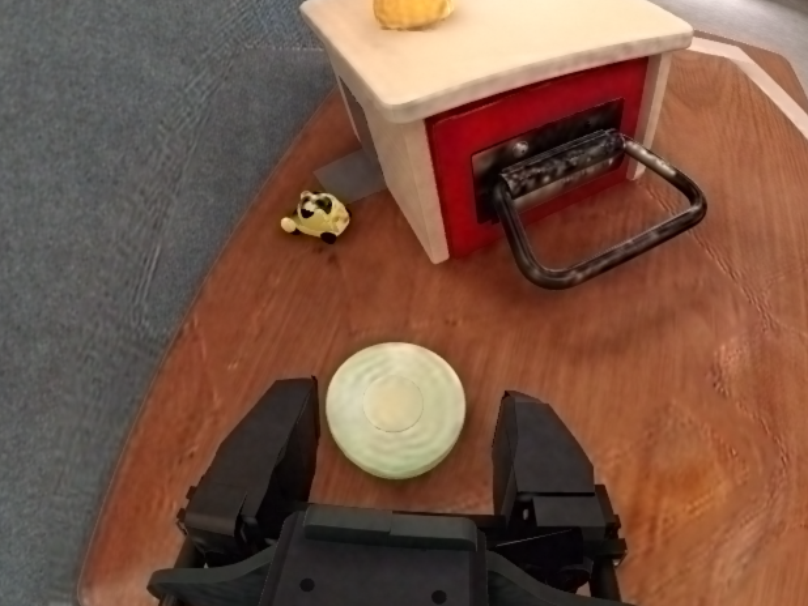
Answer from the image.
Ranking the yellow toy at (322,223) and the green toy half cabbage by depth, the farther comes out as the yellow toy.
Measured from the camera, the wooden drawer box is 15.9 cm away.
A grasp on the green toy half cabbage requires a jaw opening of about 5.0 cm.
The yellow toy at (322,223) and the green toy half cabbage at (402,412) are 12.3 cm apart.
